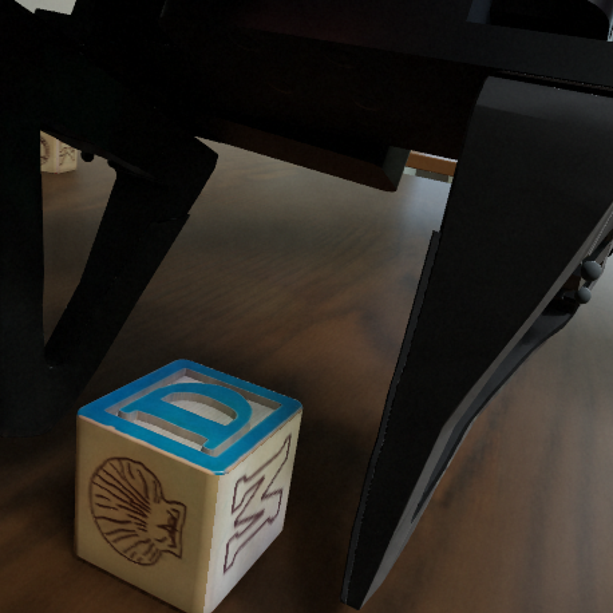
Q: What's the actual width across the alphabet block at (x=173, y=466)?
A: roughly 1.7 inches
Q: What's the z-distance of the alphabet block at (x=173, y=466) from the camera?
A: roughly 3.8 inches
